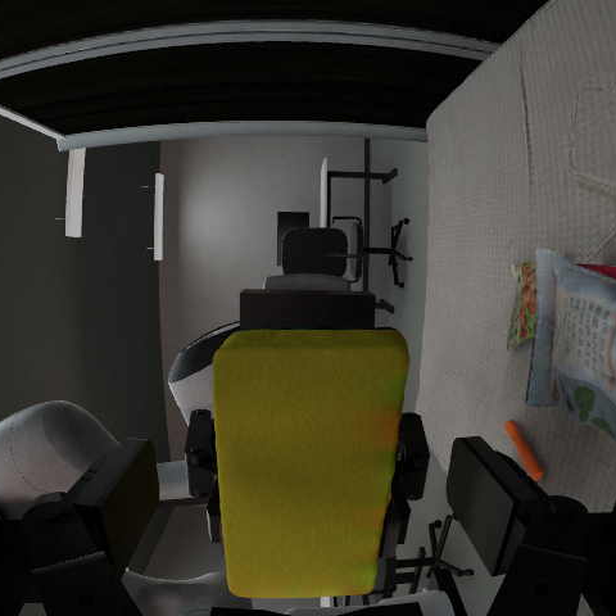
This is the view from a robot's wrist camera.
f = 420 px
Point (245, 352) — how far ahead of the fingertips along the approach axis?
0.3 in

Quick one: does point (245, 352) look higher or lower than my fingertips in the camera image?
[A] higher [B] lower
[A] higher

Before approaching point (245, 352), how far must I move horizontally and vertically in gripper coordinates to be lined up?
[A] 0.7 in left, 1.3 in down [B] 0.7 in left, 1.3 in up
[B] 0.7 in left, 1.3 in up

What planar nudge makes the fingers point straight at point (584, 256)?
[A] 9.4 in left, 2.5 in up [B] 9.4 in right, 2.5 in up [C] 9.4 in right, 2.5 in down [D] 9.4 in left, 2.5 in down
[B] 9.4 in right, 2.5 in up

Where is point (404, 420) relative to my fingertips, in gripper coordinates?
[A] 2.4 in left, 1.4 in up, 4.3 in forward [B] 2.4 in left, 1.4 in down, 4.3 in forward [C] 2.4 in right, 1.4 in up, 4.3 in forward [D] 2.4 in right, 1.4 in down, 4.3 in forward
[D] 2.4 in right, 1.4 in down, 4.3 in forward

